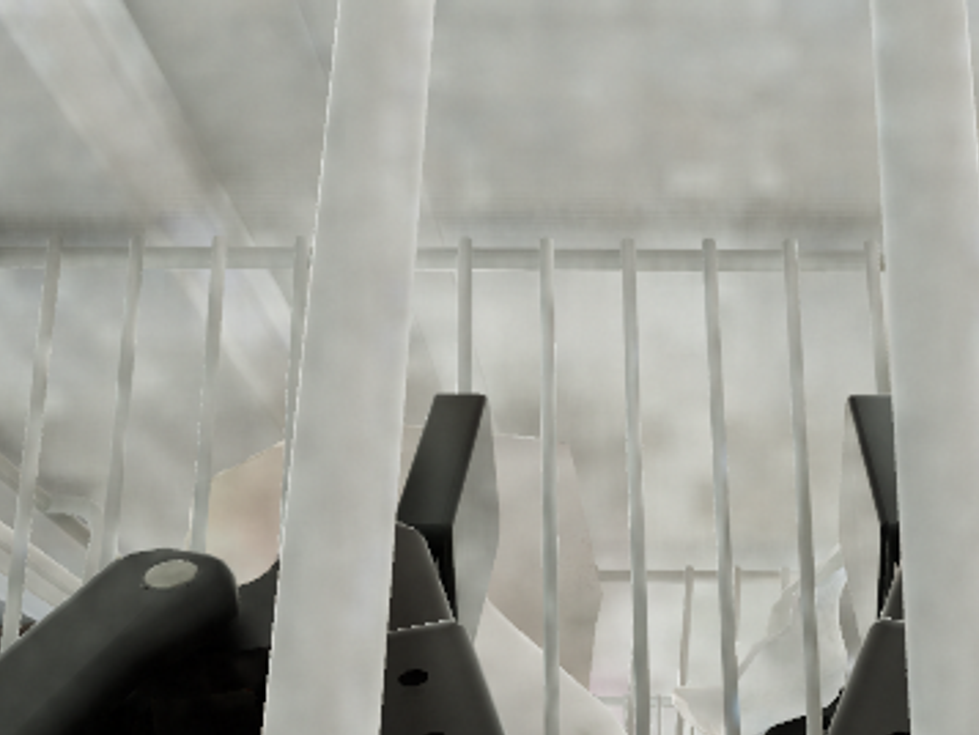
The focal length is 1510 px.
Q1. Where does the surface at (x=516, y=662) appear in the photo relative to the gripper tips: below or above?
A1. The surface at (x=516, y=662) appears below the gripper tips in the photo.

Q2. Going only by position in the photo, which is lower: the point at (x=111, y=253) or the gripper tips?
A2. The gripper tips are lower in the photo.

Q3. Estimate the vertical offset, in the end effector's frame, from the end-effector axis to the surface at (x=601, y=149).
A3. Estimate: 2.8cm up.

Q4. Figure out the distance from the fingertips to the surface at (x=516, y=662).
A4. It's 12.0cm.

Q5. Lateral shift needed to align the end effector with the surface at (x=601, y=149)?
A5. Close to 1.0cm left.

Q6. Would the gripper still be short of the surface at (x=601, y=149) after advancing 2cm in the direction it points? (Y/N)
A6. Y

